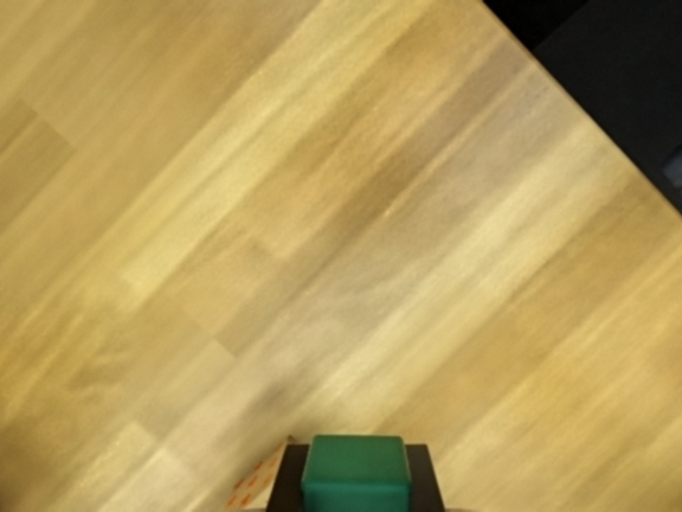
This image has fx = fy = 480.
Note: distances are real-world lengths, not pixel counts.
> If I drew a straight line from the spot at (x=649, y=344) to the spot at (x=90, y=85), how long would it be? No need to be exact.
22 cm
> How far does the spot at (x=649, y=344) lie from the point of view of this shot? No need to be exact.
17 cm
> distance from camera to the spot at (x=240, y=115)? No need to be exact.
17 cm
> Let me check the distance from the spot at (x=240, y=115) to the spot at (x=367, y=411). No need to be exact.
12 cm
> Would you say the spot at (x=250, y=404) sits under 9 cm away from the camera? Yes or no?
no
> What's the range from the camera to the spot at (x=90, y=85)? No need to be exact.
17 cm
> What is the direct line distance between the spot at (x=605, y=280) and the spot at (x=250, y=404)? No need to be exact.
14 cm
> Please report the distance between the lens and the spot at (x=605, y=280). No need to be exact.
17 cm
